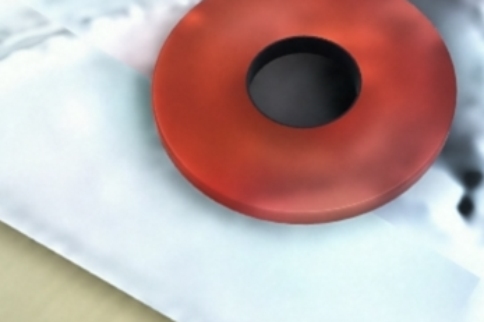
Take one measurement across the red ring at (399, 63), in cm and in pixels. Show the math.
Physical size ≈ 9.7 cm
Opposite edges: (152, 96), (457, 96)
Size in pixels = 457 - 152 = 305 px
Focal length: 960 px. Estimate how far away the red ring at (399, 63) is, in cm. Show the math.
Depth = focal length · physical size / size in pixels = 960 · 9.7 / 305 = 30.5 cm
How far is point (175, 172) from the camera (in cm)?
30.3
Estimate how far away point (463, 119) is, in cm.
31.4
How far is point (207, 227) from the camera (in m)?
0.293
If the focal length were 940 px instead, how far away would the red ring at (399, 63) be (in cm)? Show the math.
Depth = focal length · physical size / size in pixels = 940 · 9.7 / 305 = 29.9 cm
